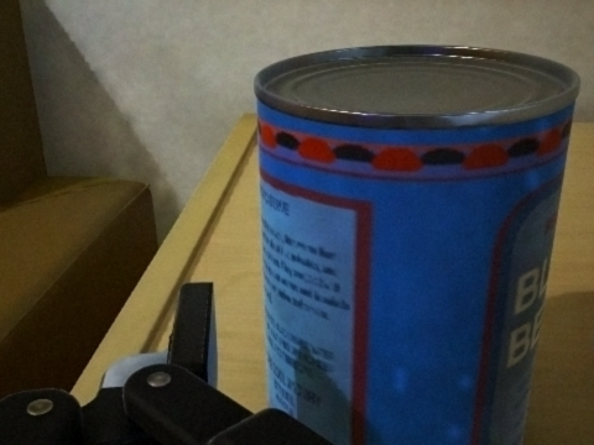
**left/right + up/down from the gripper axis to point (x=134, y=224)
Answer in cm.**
left: 12.3 cm, down: 11.2 cm

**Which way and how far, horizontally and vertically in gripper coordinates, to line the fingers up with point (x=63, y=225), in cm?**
left: 16.3 cm, down: 9.4 cm

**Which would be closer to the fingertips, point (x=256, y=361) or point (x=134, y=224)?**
point (x=256, y=361)

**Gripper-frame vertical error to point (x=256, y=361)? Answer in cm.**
down: 6.4 cm

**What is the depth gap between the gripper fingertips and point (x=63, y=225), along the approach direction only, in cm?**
28.5 cm

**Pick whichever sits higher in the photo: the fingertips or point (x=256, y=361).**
the fingertips

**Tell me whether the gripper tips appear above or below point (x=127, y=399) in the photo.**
above

